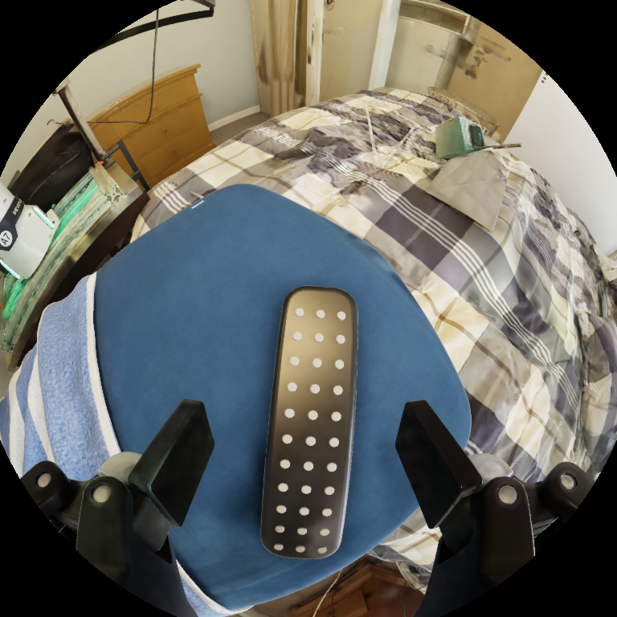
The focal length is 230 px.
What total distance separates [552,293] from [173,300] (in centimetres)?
76.4

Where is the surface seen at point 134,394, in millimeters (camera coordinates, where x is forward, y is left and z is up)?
(125, 125, -61)

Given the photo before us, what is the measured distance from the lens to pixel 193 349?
0.14 metres

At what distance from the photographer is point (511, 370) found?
10.94 inches

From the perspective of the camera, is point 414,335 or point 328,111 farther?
point 328,111

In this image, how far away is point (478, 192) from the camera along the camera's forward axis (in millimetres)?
358

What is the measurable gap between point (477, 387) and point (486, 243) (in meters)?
0.28

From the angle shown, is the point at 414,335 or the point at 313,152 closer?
the point at 414,335

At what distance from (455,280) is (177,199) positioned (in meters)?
0.58

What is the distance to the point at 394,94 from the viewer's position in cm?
67.0

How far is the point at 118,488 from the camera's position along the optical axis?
0.02 meters

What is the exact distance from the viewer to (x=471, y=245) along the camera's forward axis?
0.36m

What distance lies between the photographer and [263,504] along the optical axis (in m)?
0.09

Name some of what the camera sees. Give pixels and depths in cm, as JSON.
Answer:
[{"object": "green container", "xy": [459, 143], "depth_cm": 40.8}, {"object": "black remote", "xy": [320, 386], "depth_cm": 11.7}, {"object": "gray tapered panel", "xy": [480, 198], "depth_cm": 35.7}]

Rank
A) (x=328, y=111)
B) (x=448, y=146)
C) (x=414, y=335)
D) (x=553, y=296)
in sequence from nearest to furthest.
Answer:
(x=414, y=335), (x=553, y=296), (x=448, y=146), (x=328, y=111)

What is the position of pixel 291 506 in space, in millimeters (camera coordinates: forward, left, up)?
(90, 9, -104)

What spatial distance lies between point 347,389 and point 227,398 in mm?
72

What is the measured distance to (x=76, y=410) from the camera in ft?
0.34
